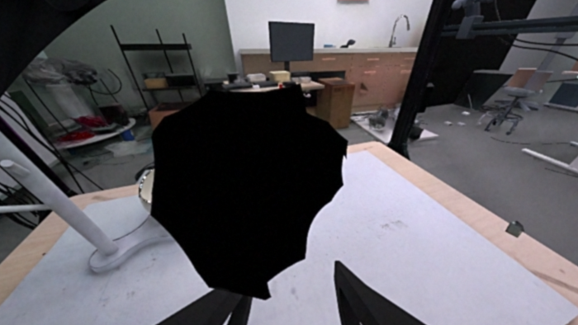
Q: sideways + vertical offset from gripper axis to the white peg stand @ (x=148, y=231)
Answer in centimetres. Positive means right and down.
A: (-29.0, 11.1)
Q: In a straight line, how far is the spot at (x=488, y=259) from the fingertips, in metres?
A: 0.403
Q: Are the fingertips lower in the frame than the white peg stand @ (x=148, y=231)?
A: yes
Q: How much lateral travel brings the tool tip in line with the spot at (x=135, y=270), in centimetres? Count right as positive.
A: -27.1
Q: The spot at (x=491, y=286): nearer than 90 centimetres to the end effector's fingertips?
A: yes
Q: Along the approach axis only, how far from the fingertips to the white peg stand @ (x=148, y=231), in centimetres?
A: 22.3
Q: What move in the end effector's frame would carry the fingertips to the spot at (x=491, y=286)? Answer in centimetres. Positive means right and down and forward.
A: (30.1, 15.4, 13.8)
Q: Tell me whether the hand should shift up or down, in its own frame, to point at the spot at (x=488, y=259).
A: down
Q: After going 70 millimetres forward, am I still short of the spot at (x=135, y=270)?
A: yes
